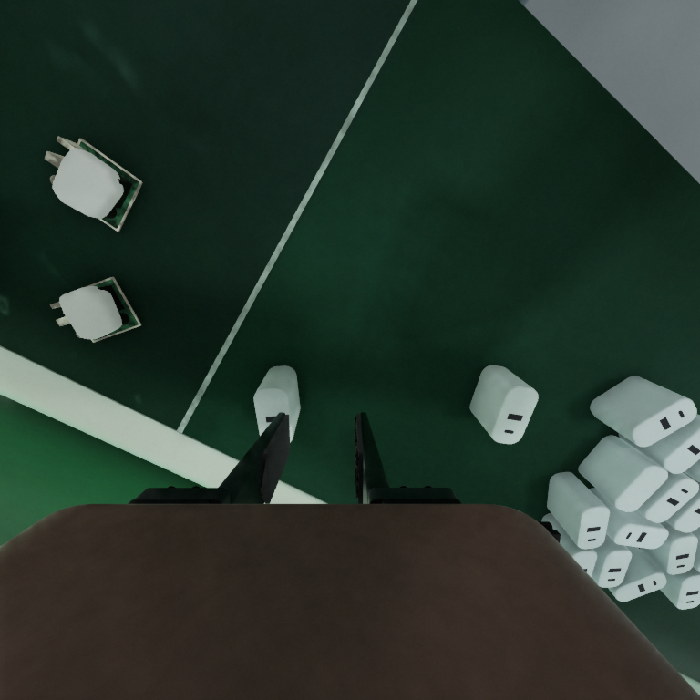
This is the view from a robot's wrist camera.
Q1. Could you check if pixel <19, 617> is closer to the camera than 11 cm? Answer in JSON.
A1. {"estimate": true}

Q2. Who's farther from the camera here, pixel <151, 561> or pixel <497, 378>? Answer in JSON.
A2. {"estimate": "pixel <497, 378>"}

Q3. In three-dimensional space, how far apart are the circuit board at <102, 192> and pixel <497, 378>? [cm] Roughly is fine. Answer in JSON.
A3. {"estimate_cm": 29}

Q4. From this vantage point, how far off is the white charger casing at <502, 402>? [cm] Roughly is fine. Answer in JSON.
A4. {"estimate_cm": 22}

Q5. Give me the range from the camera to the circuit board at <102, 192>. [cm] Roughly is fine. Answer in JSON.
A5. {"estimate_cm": 18}

